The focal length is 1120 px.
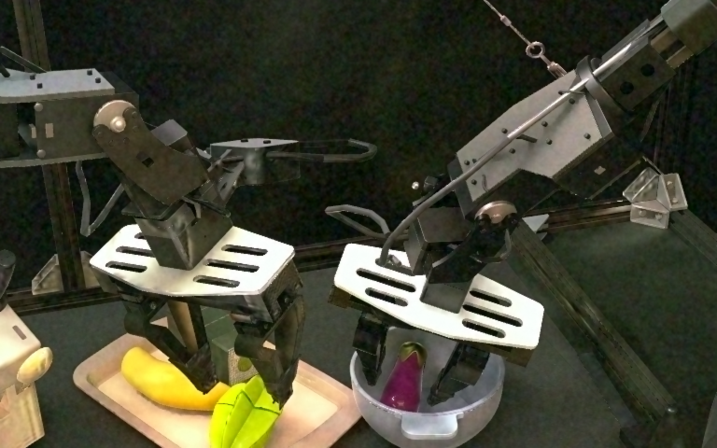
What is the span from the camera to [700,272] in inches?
42.06

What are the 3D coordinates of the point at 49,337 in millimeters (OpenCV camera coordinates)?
(-274, 101, 989)

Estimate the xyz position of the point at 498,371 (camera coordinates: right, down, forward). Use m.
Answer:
(0.108, 0.114, 0.861)

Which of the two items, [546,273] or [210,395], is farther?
[546,273]

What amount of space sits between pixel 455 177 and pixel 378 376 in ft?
0.73

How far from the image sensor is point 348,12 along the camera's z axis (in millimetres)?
995

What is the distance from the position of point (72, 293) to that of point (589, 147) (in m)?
0.56

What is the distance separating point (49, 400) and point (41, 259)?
0.17 meters

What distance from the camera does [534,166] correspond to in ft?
2.15

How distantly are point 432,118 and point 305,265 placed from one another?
188mm

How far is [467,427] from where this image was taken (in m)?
0.81

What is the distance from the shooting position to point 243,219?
1.06 m

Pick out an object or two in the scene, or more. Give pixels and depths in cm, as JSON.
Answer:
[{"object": "cream utensil", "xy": [32, 370], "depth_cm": 79.3}, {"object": "toy eggplant", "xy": [409, 370], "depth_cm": 87.4}]

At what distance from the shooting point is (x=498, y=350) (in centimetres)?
79.0

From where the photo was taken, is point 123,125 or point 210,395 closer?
point 123,125

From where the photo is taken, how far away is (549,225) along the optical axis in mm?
1139

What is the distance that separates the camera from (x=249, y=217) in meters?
1.06

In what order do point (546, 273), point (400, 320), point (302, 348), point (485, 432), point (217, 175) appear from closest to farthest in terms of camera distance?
point (217, 175), point (400, 320), point (485, 432), point (302, 348), point (546, 273)
